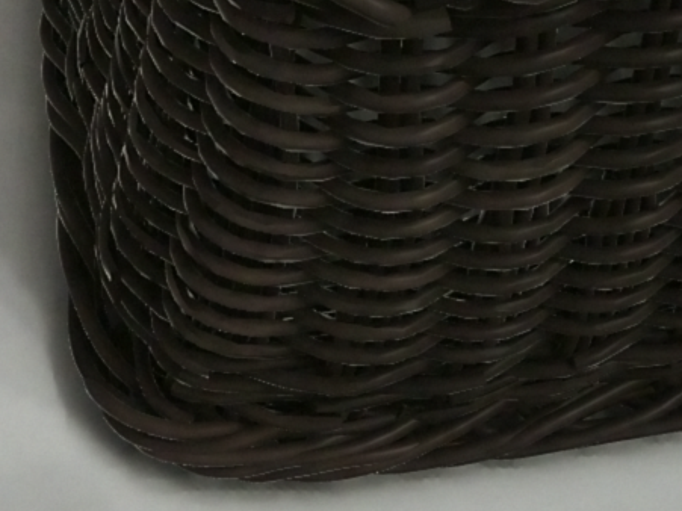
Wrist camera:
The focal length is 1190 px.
Relative to the camera, is the point at (x=177, y=62) nearer than the point at (x=15, y=144)? Yes or no?
yes
Distance to the point at (x=129, y=446) exceeds distance to the point at (x=584, y=232) by how much?
approx. 3.0 cm
Find the real distance, not the image one, between the point at (x=129, y=446) and the point at (x=177, y=62).
approx. 7.5 cm
How much farther off is the point at (x=460, y=490) than the point at (x=578, y=218)?
approx. 2.9 cm
